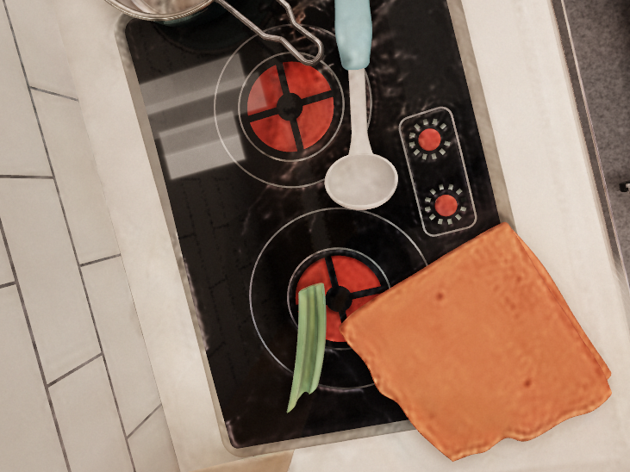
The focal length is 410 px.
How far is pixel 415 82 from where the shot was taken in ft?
0.705

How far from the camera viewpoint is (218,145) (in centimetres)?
23.9

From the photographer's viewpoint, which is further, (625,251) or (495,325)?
(625,251)

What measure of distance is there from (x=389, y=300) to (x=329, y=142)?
0.094 m

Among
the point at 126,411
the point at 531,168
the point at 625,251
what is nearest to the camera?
the point at 531,168

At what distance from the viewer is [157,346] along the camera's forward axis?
0.876ft

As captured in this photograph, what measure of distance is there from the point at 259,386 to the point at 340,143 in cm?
15.3

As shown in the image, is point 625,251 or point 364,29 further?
point 625,251

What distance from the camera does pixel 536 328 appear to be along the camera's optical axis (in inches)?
8.44

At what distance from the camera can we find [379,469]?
25.2cm

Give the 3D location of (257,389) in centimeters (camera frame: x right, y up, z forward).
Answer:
(-3.4, -9.2, 25.4)

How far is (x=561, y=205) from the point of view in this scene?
214 mm

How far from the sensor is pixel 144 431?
0.825 feet

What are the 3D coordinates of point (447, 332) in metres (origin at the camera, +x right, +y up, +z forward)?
(0.073, -0.052, 0.223)

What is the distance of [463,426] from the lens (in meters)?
0.228

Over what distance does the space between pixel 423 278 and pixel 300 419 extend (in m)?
0.114

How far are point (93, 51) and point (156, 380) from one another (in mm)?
209

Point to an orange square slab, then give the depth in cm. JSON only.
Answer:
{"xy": [485, 338], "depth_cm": 21.9}
